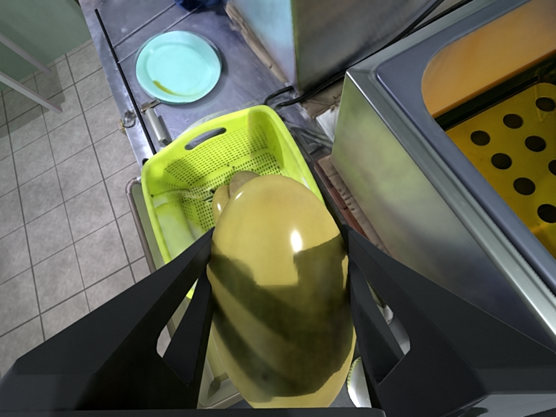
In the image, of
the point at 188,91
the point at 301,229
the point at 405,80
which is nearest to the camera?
the point at 301,229

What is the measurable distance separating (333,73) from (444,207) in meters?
0.309

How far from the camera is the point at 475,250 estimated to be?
13.4cm

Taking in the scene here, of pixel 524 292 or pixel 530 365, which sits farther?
pixel 524 292

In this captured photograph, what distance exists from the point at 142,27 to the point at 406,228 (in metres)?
0.835

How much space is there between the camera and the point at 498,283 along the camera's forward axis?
130 millimetres

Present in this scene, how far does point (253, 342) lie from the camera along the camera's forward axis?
9.8cm

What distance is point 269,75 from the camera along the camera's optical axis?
518 mm

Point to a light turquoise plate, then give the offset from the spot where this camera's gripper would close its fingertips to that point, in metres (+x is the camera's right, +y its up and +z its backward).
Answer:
(193,70), offset (-0.213, 0.356, -0.438)

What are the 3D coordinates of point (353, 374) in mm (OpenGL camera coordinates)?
(120, -262, -352)

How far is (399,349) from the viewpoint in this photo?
0.086m

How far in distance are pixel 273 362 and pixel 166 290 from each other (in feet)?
0.217

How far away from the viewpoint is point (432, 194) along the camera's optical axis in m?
0.145

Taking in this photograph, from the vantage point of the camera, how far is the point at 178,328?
9.1 cm

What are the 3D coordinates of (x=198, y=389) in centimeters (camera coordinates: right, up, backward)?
(-3.1, -7.1, -8.7)

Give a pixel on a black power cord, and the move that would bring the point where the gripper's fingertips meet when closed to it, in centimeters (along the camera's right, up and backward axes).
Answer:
(408,30), offset (18.9, 27.2, -20.8)

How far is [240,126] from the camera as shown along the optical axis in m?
0.402

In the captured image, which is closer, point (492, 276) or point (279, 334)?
point (279, 334)

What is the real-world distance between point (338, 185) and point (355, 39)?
21.3cm
